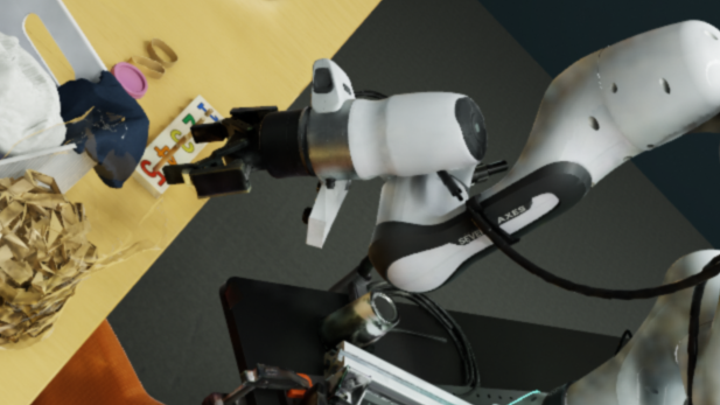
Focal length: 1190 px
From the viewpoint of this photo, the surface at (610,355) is 7 feet away.
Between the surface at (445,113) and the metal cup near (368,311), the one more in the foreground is the surface at (445,113).
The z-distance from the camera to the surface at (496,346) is 6 feet.
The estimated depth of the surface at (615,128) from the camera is 4 feet.
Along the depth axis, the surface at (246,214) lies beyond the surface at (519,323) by 3 feet.
